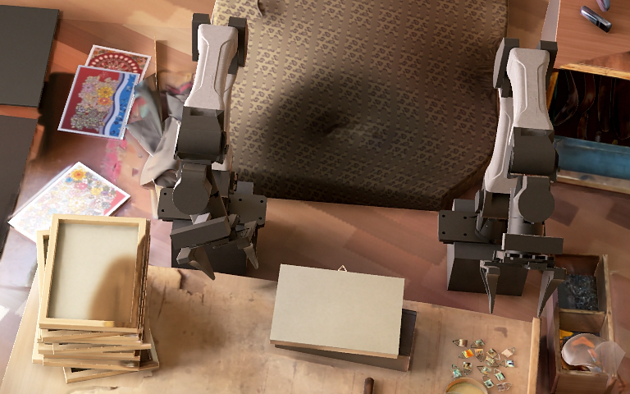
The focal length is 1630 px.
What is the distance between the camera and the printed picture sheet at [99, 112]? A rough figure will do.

~3.3 metres

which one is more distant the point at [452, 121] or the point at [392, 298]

the point at [452, 121]

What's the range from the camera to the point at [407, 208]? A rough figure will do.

~3.2 metres

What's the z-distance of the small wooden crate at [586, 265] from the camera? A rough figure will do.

~3.1 metres

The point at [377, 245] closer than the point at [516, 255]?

no

